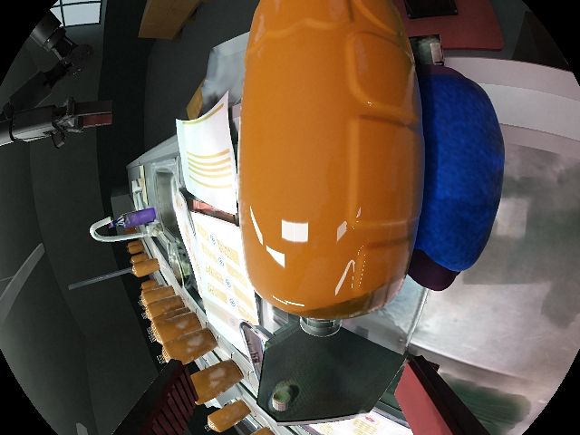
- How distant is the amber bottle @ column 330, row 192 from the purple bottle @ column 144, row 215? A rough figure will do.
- 105 centimeters
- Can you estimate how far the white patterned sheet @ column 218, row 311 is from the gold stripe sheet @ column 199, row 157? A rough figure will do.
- 33 centimeters
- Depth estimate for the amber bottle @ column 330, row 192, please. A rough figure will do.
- 6 centimeters
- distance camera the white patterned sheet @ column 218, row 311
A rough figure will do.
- 45 centimeters
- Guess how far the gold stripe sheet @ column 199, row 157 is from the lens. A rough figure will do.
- 37 centimeters
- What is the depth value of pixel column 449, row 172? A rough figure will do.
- 8 centimeters
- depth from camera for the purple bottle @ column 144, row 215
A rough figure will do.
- 86 centimeters
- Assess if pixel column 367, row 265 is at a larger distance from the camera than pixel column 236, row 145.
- No
